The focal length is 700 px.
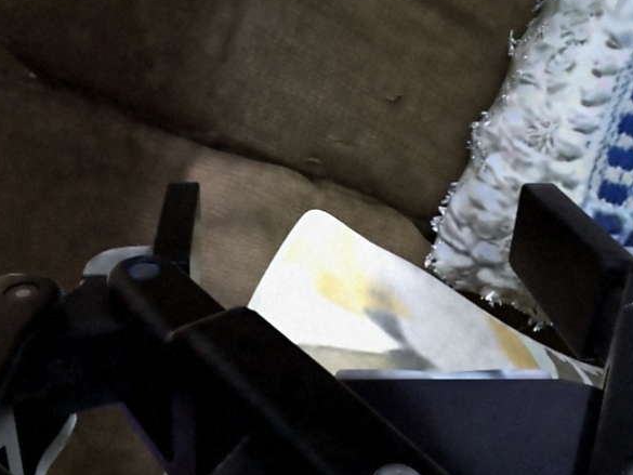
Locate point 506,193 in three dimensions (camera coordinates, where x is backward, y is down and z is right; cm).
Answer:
(-52.6, -3.3, 13.7)

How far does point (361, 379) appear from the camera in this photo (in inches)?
3.80

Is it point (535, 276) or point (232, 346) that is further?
point (535, 276)

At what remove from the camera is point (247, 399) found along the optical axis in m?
0.082

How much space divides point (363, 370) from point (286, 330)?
0.222 metres

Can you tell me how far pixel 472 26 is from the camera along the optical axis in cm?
53.5

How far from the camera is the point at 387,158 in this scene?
1.825 ft

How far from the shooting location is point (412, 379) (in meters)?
0.097

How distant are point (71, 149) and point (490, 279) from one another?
1.073 ft

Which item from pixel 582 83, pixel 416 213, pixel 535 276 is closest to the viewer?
pixel 535 276

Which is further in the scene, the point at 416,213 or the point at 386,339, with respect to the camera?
the point at 416,213

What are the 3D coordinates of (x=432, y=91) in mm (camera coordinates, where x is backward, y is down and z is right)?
(-547, -114, 89)

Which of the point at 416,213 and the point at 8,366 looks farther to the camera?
the point at 416,213

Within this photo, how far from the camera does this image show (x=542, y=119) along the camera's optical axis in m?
0.506

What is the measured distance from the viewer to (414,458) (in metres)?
0.076

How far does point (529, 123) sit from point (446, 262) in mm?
133

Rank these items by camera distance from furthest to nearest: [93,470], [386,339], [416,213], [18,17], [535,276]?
[416,213] > [93,470] > [18,17] > [386,339] > [535,276]

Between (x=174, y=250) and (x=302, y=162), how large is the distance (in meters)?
0.414

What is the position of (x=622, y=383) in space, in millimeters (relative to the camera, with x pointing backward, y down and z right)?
(-88, 17, 35)

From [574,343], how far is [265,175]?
0.390 meters

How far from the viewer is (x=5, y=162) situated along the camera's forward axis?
431mm

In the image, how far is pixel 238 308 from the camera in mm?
97
